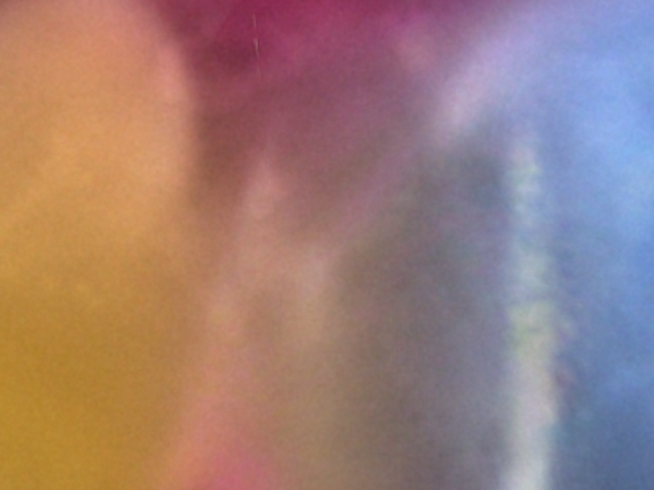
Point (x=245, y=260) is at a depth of 13 cm.
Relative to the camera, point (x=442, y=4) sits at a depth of 13 cm.
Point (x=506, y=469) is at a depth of 11 cm.
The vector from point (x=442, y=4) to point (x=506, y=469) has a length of 5 cm.
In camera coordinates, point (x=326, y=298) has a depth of 13 cm.
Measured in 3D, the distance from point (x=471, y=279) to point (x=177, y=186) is 3 cm.
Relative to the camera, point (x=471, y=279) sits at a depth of 12 cm.
